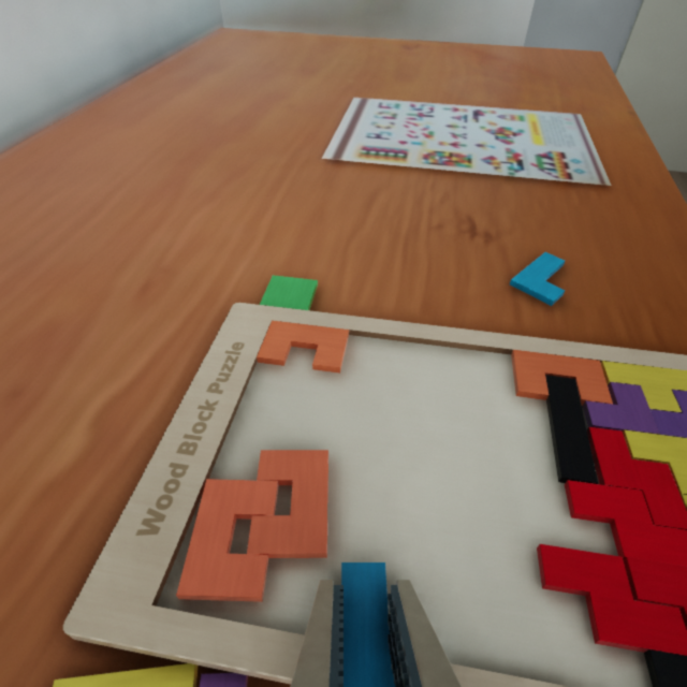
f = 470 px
### Which of the red zigzag block at (612,628) and the picture instruction sheet at (355,134) is the camera farther from?
picture instruction sheet

### Which of the spot at pixel (254,70) and the black bar block at (568,429) is the camera farther from?
spot at pixel (254,70)

### Which of the orange block at (286,465) and the spot at pixel (371,265) is the camera farther from?
spot at pixel (371,265)

### Which of the spot at pixel (2,192) and the spot at pixel (196,248) is the camera farther from?
spot at pixel (2,192)

